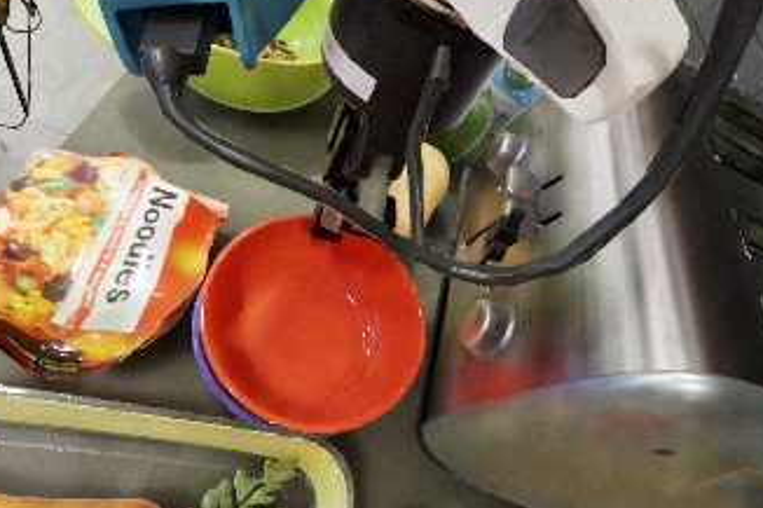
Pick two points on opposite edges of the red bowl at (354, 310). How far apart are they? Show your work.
Real span ≈ 13.9 cm
Edge pixels: (203, 286), (420, 367)
Span in the image = sqrt((420 - 203)^2 + (367 - 286)^2) = 232 px
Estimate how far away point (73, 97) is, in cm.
135.6
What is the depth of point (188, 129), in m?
0.097
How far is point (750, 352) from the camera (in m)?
0.185
